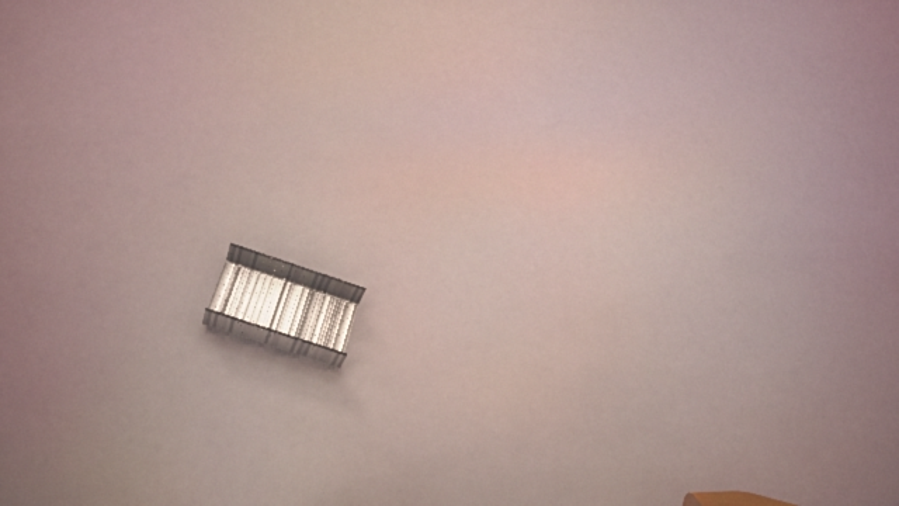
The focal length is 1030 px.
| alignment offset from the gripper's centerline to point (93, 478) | 0.052 m to the left, then 0.033 m down |
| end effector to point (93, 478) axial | 0.047 m |
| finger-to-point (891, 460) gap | 0.129 m |
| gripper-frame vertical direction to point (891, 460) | Down |
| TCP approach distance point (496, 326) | 0.083 m |
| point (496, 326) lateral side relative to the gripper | Right |
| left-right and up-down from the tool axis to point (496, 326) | 0.010 m to the right, then 0.030 m down |
